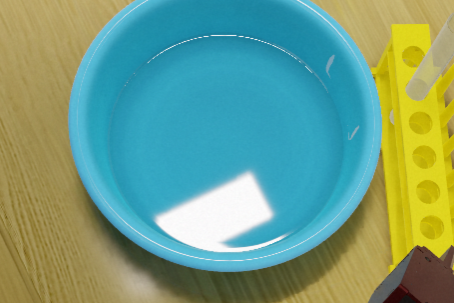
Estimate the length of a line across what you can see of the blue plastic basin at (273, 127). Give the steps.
Real size ≈ 26.7 cm
Edges: (69, 131), (382, 131)
Size in pixels = 382 - 69 = 313 px
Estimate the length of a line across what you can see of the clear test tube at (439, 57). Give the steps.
Real size ≈ 1.9 cm
Edges: (429, 49), (448, 63)
Size in pixels = √((448 - 429)² + (63 - 49)²) = 24 px
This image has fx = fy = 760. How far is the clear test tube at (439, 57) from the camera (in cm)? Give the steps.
Distance from the camera = focal length · real size / size in pixels = 760 · 1.9 / 24 = 60.2 cm
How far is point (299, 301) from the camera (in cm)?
71.4
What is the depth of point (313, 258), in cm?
72.5
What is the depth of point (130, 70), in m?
0.715
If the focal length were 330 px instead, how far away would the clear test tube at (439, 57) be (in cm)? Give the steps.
Distance from the camera = focal length · real size / size in pixels = 330 · 1.9 / 24 = 26.1 cm
